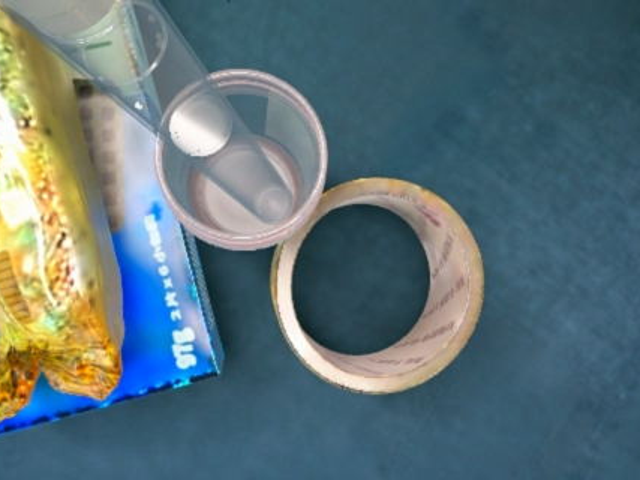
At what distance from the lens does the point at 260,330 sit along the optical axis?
274 mm

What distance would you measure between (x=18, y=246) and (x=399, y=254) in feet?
0.585

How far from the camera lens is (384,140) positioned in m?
0.283

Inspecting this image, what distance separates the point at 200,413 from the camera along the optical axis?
270 mm

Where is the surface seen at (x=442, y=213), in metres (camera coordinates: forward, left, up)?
(0.231, -0.052, 0.011)

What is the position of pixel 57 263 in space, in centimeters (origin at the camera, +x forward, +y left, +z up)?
(16.7, 8.1, -0.7)

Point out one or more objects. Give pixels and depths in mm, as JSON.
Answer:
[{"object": "clear tube", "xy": [189, 101], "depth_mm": 119}, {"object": "yellow tape roll", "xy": [433, 329], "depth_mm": 255}]

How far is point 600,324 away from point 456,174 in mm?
114

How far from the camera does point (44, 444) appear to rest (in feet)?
0.856

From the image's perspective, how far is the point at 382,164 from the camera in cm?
28.2

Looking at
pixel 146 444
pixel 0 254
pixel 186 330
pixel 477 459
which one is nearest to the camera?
pixel 0 254

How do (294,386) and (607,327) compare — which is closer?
(294,386)

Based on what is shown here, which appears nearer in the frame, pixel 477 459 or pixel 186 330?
pixel 186 330

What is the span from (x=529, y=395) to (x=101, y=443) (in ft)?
0.725

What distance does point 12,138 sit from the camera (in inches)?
6.47

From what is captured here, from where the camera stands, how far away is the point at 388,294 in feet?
0.926

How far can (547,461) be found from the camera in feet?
0.958

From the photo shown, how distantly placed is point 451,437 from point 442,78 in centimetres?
18.8
